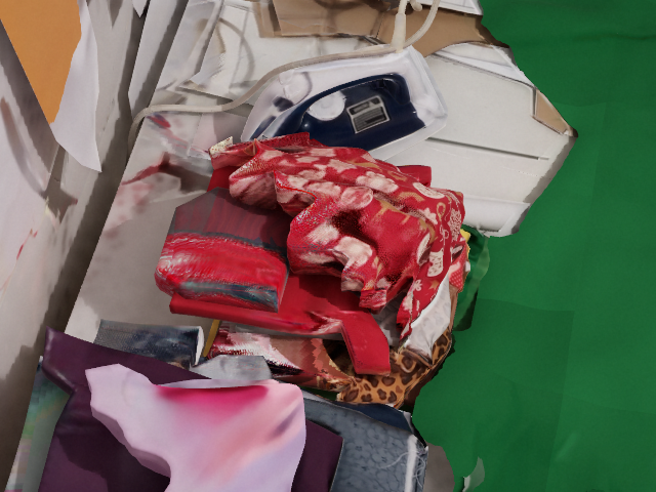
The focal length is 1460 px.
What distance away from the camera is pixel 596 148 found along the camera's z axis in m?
1.601

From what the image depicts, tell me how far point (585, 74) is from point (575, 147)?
0.359ft

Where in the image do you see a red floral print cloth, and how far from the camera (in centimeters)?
(209, 245), 137.1 centimeters

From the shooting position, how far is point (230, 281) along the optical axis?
1.348 meters

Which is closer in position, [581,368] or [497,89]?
[581,368]

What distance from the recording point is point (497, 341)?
1.448 m

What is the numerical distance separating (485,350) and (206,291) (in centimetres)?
28.6

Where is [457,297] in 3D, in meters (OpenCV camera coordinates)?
(0.131, 0.052, 1.478)

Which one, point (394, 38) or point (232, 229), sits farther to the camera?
point (394, 38)

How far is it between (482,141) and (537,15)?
0.164 m

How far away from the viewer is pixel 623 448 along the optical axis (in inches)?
55.30

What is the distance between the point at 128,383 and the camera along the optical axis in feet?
3.874

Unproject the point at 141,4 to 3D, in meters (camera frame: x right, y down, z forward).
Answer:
(-0.202, -0.262, 1.584)

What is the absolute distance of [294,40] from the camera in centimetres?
171.6

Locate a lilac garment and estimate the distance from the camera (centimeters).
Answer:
(227, 431), 115.8 centimeters

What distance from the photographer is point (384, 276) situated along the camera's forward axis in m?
1.342

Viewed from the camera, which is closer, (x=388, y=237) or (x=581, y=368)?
(x=388, y=237)

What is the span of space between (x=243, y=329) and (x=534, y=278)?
326 mm

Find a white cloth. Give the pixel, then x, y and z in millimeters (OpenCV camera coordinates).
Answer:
(439, 310), at (108, 62, 1417)

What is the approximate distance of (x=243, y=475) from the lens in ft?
3.821

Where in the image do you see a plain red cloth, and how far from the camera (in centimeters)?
[330,311], 137.1 centimeters
